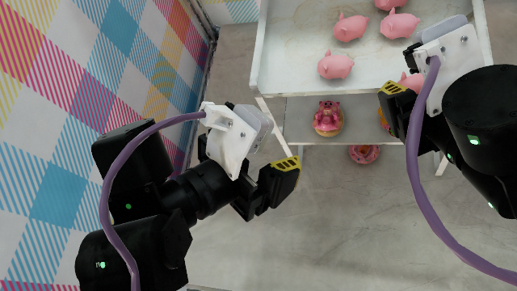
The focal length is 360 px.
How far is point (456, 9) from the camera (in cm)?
47.5
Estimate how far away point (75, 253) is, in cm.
61.5
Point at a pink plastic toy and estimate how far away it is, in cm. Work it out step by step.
Position in the image: (393, 26)
Edge pixels: (384, 18), (412, 32)
Size in pixels = sqrt((412 - 384)**2 + (32 - 18)**2) = 31 px
Physical size ~ 4.1 cm
Distance = focal length * physical size / size in pixels = 360 * 4.1 / 31 = 47.6 cm
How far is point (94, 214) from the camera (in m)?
0.65
